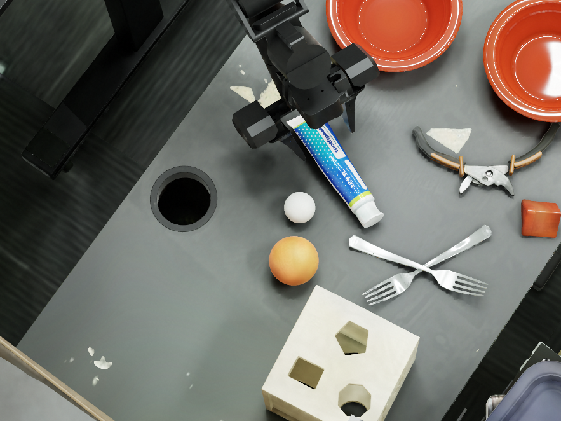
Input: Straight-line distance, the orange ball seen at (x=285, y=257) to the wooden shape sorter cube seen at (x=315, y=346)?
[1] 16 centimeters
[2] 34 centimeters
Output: [1] 16 centimeters
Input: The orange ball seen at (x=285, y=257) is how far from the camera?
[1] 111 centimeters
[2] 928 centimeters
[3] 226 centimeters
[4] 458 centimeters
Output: [3] 226 centimeters
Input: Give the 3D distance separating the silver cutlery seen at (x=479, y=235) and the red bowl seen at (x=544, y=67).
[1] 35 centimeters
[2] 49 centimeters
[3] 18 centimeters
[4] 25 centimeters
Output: [4] 25 centimeters
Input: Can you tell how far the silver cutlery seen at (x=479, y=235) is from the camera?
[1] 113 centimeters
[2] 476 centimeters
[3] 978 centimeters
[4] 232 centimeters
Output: [4] 232 centimeters
